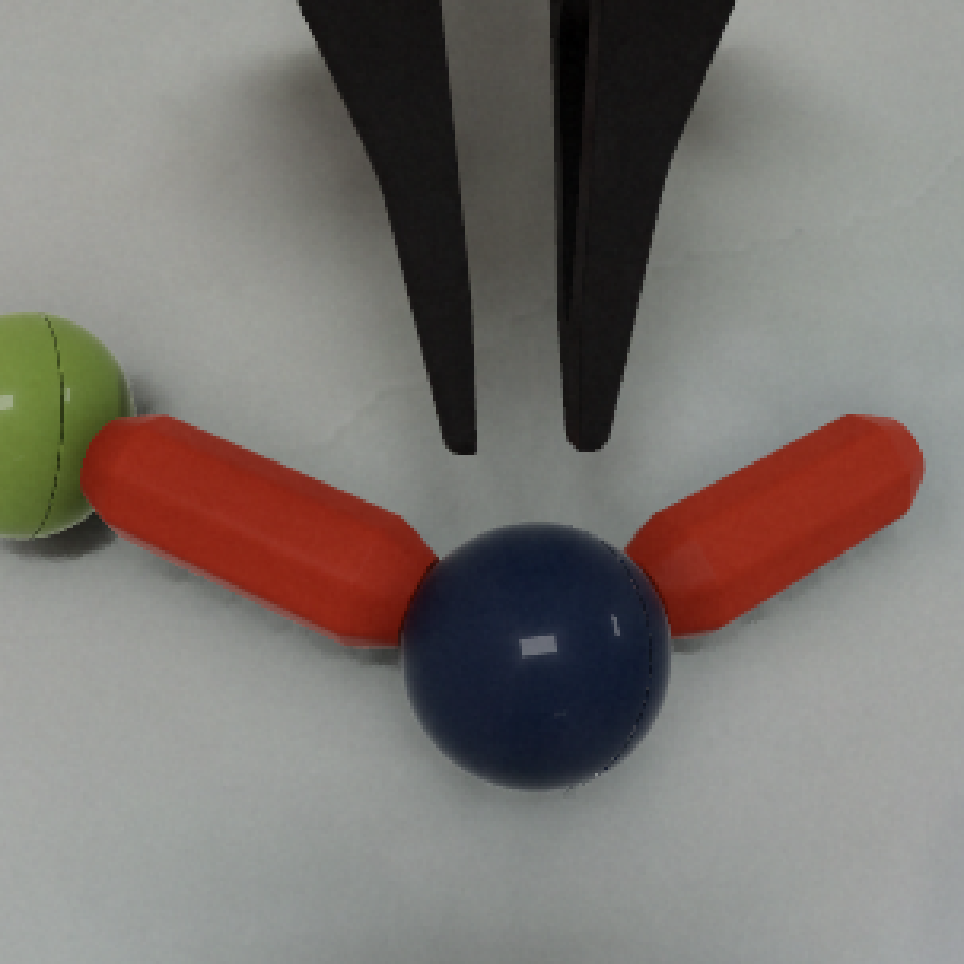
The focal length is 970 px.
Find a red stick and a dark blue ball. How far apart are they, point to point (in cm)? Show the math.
Red stick: pixel (746, 548), depth ~ 12.3 cm
Dark blue ball: pixel (561, 634), depth ~ 10.7 cm
Gap in the image plane ~ 2.8 cm
Depth gap = 12.3 - 10.7 = 1.6 cm
Distance = sqrt(gap in the image plane**2 + depth gap**2) = sqrt(2.8**2 + 1.6**2) = 3.2 cm
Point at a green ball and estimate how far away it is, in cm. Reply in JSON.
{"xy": [7, 402], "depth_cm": 11.7}
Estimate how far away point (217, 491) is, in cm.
12.0
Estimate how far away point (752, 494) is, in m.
0.125
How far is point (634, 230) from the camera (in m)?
0.093
